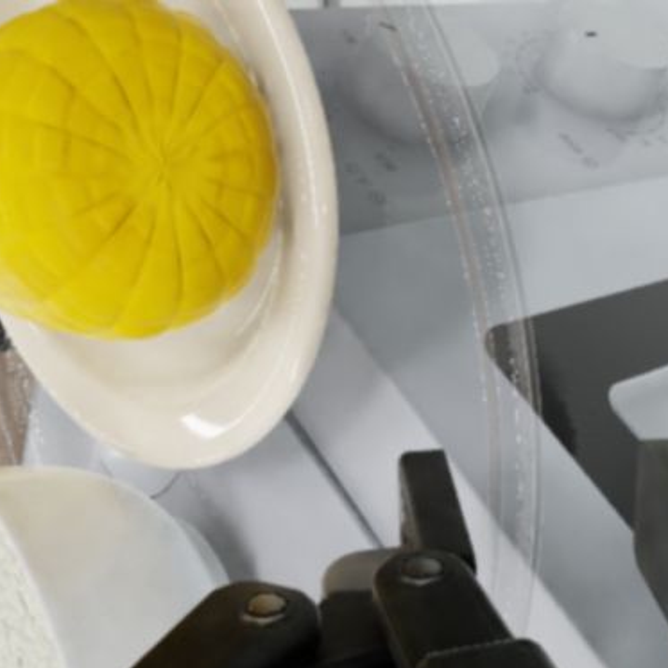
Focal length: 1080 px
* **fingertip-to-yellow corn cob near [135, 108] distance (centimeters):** 9
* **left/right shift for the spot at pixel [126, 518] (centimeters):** left: 8
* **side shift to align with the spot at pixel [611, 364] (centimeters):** right: 3
